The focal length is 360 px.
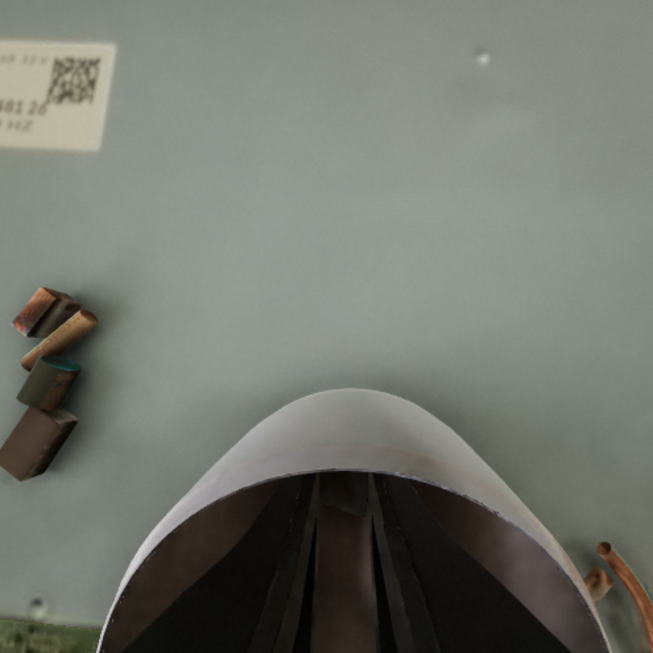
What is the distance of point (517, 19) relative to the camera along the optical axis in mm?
127

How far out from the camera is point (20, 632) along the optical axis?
0.402ft

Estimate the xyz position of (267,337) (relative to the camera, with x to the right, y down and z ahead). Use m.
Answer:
(-0.020, 0.003, 0.125)

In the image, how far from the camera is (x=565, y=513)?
112 mm

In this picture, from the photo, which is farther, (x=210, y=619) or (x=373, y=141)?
(x=373, y=141)

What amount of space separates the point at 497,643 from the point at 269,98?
15.8 centimetres

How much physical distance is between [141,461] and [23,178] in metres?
0.115

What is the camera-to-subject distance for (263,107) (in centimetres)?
13.2

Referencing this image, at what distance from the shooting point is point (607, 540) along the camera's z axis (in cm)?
11.0

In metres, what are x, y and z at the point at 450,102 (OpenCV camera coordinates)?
(0.047, -0.084, 0.126)

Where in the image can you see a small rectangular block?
(33, 319)

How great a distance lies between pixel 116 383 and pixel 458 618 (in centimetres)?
12.3

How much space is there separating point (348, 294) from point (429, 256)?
1.23 inches

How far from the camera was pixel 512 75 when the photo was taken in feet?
0.411

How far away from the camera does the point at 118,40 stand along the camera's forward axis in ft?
0.459

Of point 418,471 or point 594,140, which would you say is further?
point 594,140

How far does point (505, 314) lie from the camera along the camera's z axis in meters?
0.118
